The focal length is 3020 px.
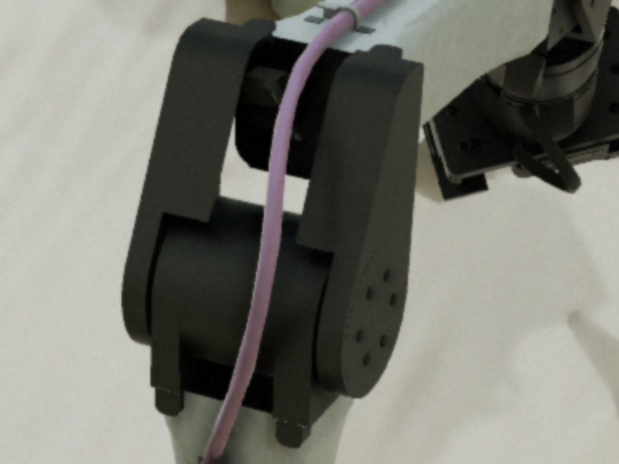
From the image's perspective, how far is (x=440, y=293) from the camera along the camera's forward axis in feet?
5.225

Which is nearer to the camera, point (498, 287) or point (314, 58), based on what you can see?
point (314, 58)

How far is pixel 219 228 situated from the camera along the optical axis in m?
1.118

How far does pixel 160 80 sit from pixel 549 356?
0.996 ft

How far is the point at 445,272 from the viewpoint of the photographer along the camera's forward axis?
1602 millimetres

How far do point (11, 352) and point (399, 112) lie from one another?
1.831 feet

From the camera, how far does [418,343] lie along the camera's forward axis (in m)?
1.572

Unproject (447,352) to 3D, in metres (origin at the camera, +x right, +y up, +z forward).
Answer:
(0.071, -0.063, 1.569)

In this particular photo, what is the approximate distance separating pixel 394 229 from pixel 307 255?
3.6cm

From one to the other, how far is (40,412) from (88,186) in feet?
0.500

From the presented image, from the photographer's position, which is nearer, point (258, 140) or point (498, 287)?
point (258, 140)

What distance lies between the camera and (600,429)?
1.523 metres

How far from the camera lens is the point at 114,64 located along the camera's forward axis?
1.729 meters

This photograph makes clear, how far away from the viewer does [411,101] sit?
3.625ft

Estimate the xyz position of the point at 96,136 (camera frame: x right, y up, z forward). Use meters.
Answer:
(-0.120, 0.054, 1.697)

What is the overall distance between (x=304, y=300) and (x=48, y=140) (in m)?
0.626

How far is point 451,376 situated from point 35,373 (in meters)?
0.222

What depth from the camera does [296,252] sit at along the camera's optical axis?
1.105 meters

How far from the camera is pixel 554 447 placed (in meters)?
1.521

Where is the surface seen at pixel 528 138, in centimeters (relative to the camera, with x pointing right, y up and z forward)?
(10.4, 4.4, 144.0)
